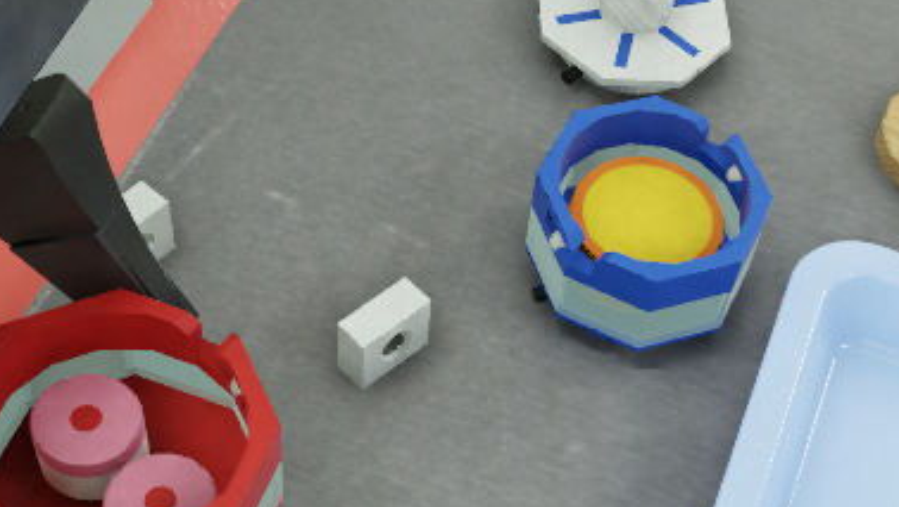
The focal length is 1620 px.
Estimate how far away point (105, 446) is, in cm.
41.6
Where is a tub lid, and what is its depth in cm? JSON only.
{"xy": [669, 10], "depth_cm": 64.1}
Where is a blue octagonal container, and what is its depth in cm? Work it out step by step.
Location: (679, 296)
Opposite edges: (587, 330), (696, 112)
Span in the image = sqrt((696 - 587)^2 + (330 - 112)^2) = 244 px
Actual span: about 8.7 cm
Depth = focal length * actual span / span in the image = 1620 * 8.7 / 244 = 57.8 cm
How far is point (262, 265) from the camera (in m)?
0.573
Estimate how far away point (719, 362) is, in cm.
58.5
